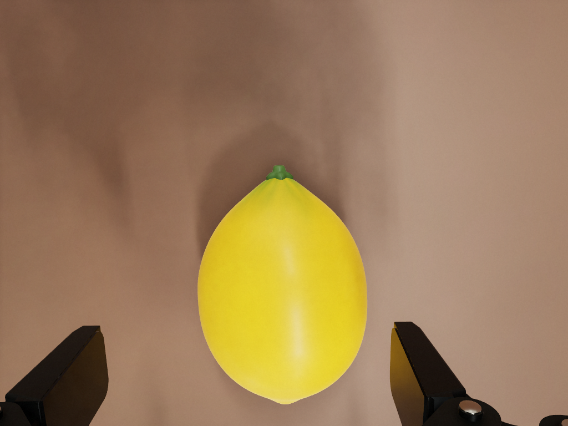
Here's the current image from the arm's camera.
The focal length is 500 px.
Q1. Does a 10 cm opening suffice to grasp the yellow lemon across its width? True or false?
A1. true

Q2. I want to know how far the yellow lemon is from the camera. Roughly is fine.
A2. approx. 17 cm

